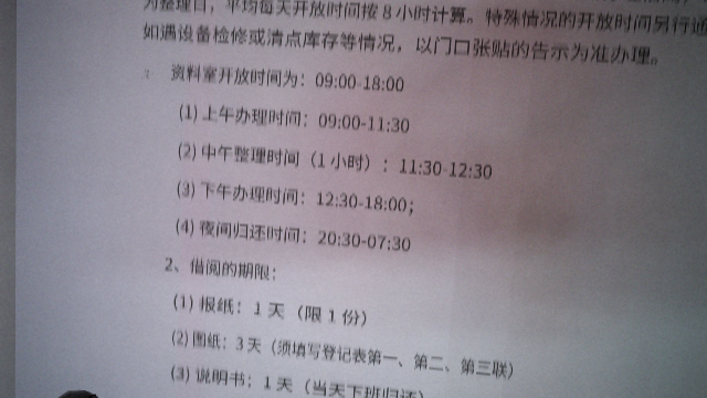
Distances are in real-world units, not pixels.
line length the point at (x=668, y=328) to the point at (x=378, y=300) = 7 centimeters.
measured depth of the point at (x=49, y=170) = 16 centimeters.
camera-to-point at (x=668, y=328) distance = 15 centimeters.
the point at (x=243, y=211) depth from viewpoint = 16 centimeters.
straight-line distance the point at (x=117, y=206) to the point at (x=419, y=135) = 8 centimeters.
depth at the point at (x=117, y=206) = 16 centimeters.
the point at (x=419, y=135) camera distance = 15 centimeters.
